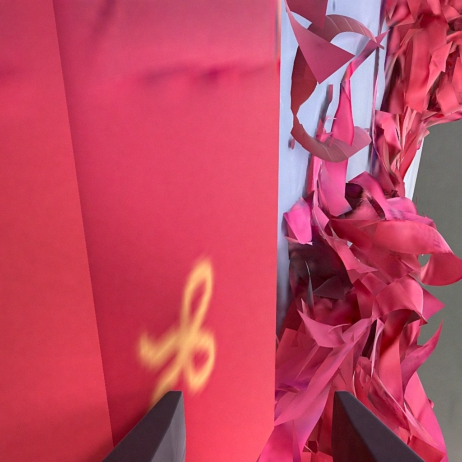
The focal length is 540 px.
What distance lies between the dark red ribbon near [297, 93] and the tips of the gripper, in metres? 0.180 metres.
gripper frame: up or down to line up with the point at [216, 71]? Up.
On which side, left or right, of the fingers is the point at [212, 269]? Left.
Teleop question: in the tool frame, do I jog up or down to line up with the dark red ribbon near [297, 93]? Up.
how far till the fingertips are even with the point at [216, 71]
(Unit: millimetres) 23 millimetres.
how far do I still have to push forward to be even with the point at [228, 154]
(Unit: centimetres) 2.7 centimetres.
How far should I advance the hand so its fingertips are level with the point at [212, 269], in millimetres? 19 millimetres.
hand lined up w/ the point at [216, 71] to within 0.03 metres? Nope.
